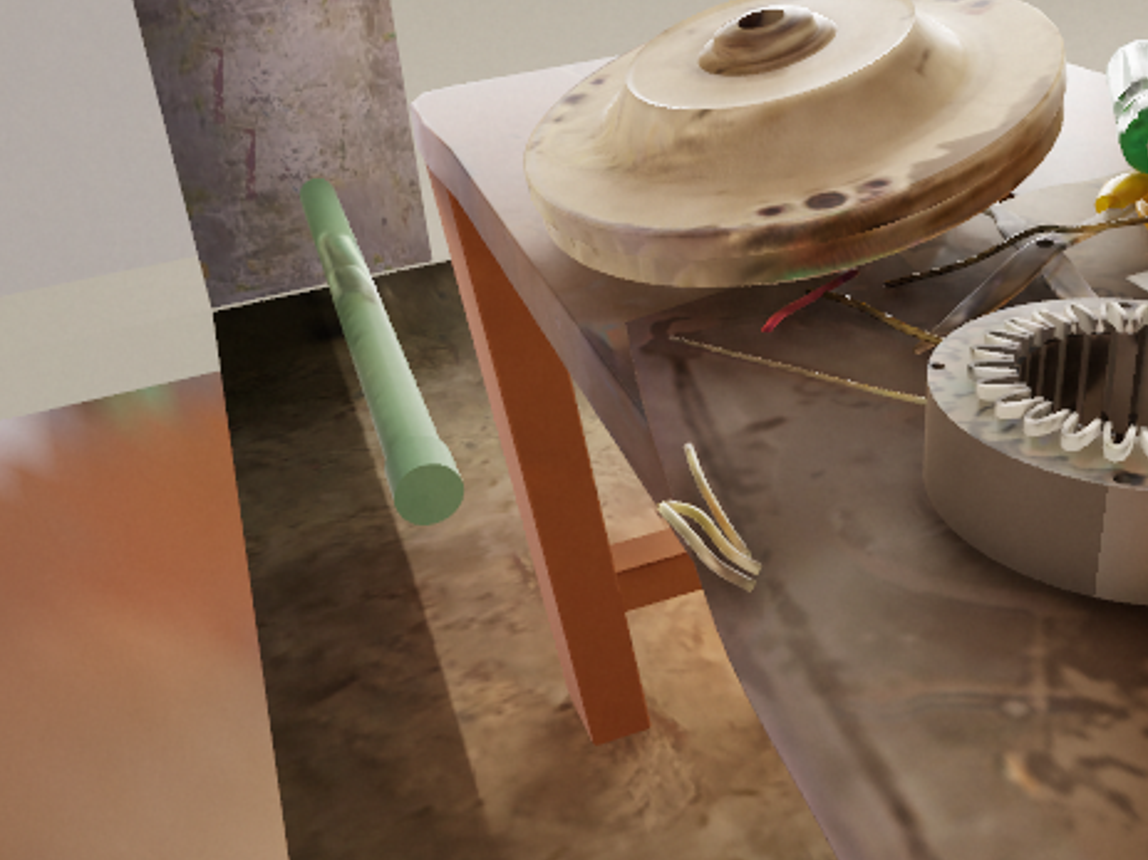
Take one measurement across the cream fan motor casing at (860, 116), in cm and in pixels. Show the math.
True span ≈ 19.0 cm
Edges: (531, 198), (1065, 65)
Span in the image = √((1065 - 531)² + (198 - 65)²) = 550 px
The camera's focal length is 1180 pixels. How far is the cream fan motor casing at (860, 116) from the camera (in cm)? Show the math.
Distance from the camera = focal length × true span / span in the image = 1180 × 19.0 / 550 = 40.8 cm
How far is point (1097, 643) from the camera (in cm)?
24.8
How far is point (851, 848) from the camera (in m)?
0.210
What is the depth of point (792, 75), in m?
0.411
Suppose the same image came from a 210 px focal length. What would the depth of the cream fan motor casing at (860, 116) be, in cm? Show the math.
Distance from the camera = focal length × true span / span in the image = 210 × 19.0 / 550 = 7.3 cm
